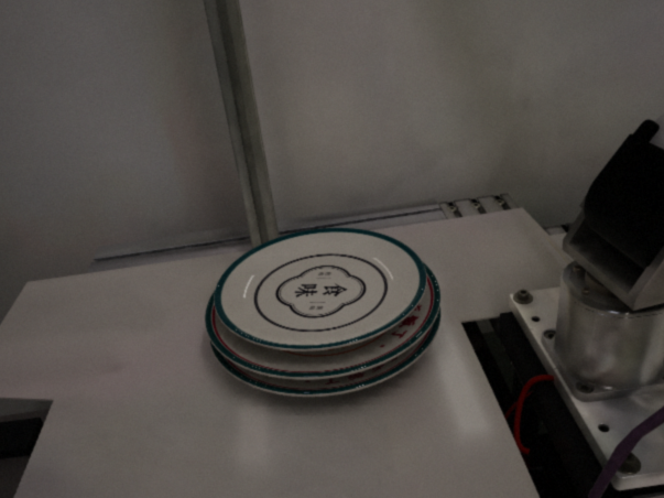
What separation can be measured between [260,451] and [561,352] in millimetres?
234

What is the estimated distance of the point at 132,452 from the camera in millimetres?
470

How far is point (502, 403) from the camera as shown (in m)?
0.540

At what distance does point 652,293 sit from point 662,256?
25 millimetres

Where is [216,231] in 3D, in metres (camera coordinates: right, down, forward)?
(-0.145, -0.021, 0.769)

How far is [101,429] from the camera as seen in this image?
1.624 ft

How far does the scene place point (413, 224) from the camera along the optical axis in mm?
733

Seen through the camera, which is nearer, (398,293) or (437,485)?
(437,485)

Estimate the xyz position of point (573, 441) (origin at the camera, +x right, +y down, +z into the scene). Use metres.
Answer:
(0.163, 0.130, 0.416)

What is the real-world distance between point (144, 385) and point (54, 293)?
0.217 metres

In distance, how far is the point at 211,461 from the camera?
45.5 cm

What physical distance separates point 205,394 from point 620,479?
12.45 inches

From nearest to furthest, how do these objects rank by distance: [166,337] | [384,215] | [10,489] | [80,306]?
1. [10,489]
2. [166,337]
3. [80,306]
4. [384,215]

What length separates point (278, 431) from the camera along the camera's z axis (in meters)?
0.473

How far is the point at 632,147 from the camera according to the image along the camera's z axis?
0.400m

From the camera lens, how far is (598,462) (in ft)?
1.312

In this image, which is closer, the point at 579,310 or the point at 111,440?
the point at 579,310
